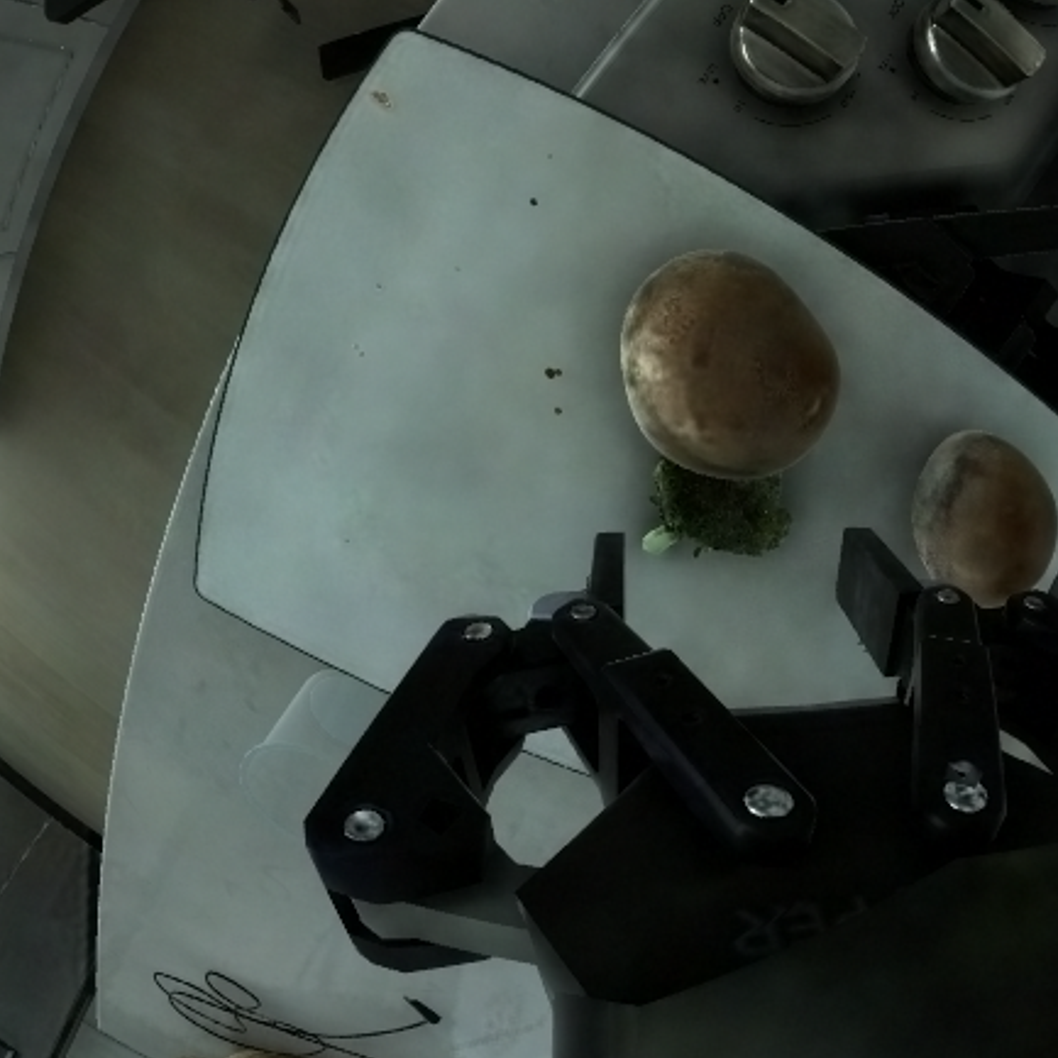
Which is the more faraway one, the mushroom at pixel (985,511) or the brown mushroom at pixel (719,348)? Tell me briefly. Looks like the mushroom.
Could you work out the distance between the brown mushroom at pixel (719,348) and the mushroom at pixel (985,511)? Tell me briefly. approx 0.092 metres
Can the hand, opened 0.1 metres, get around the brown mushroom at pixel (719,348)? yes
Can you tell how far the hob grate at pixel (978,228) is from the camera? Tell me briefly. Somewhere near 0.189 metres.
